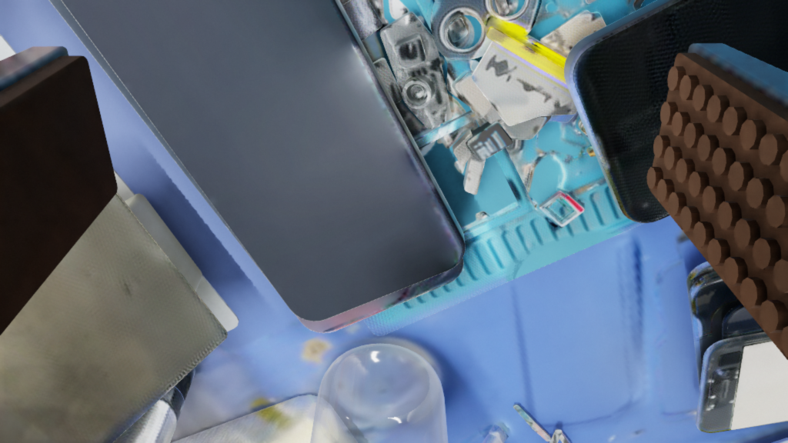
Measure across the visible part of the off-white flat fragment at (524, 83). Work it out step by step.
Physical span ≈ 2.5 cm
Edges: (503, 120), (541, 54)
Apparent span = sqrt((541 - 503)^2 + (120 - 54)^2) = 76 px
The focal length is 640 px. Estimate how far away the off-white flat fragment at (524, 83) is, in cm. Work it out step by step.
Depth = focal length * physical span / apparent span = 640 * 2.5 / 76 = 21.1 cm
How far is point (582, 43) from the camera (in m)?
0.20
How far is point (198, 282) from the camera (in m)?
0.26
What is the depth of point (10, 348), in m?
0.21
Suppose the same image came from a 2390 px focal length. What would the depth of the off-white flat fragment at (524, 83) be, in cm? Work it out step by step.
Depth = focal length * physical span / apparent span = 2390 * 2.5 / 76 = 78.6 cm
